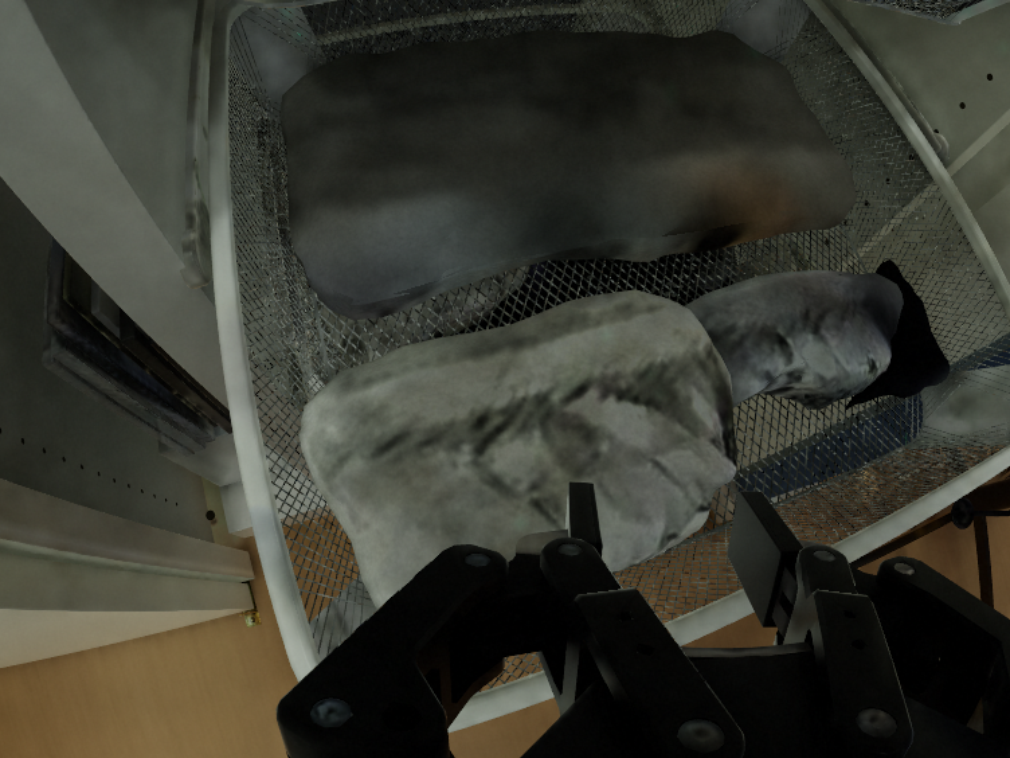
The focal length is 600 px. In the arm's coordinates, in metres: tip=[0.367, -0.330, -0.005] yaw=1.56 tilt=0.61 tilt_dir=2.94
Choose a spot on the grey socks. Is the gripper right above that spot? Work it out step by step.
Grey socks: at (832, 351)
Where the gripper would land: (598, 544)
Offset right in the picture ≈ 0.135 m
Offset up in the picture ≈ 0.114 m
Picture right, in the arm's axes = (cos(yaw), sin(yaw)) = (cos(1.56), sin(1.56)) = (0.011, 1.000)
Picture up, in the arm's axes = (-sin(yaw), cos(yaw)) = (-1.000, 0.011)
Move = offset right * picture right + offset up * picture up = 0.135 * (0.011, 1.000) + 0.114 * (-1.000, 0.011) = (-0.113, 0.136) m
Goal = tip + move = (0.367, -0.330) + (-0.113, 0.136) = (0.254, -0.194) m
Distance to move = sqrt((-0.113)^2 + 0.136^2) = 0.177 m
Lined up (within 0.02 m)? 0.177 >= 0.02, so no
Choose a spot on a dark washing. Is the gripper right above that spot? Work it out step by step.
Dark washing: at (370, 161)
Where the gripper would land: (598, 544)
Offset right in the picture ≈ -0.131 m
Offset up in the picture ≈ 0.194 m
Picture right, in the arm's axes = (cos(yaw), sin(yaw)) = (cos(1.56), sin(1.56)) = (0.011, 1.000)
Picture up, in the arm's axes = (-sin(yaw), cos(yaw)) = (-1.000, 0.011)
Move = offset right * picture right + offset up * picture up = -0.131 * (0.011, 1.000) + 0.194 * (-1.000, 0.011) = (-0.195, -0.129) m
Goal = tip + move = (0.367, -0.330) + (-0.195, -0.129) = (0.172, -0.459) m
Distance to move = sqrt((-0.195)^2 + (-0.129)^2) = 0.234 m
Lined up (within 0.02 m)? 0.234 >= 0.02, so no
